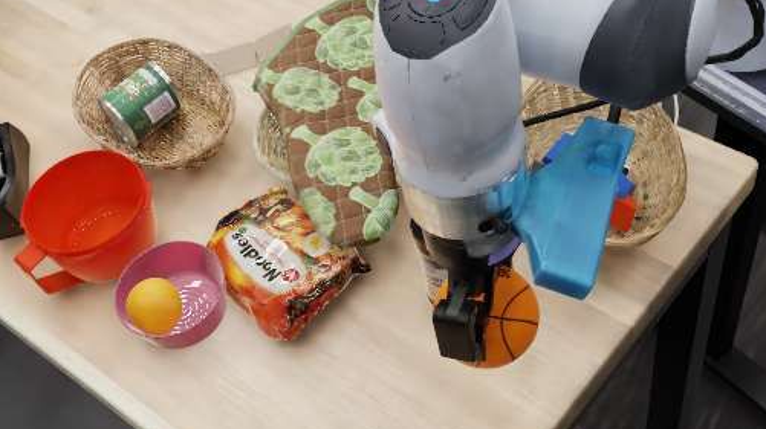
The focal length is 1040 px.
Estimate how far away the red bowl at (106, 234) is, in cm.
115.3
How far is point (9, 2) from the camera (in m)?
1.427
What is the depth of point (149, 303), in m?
1.052
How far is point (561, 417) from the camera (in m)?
0.963
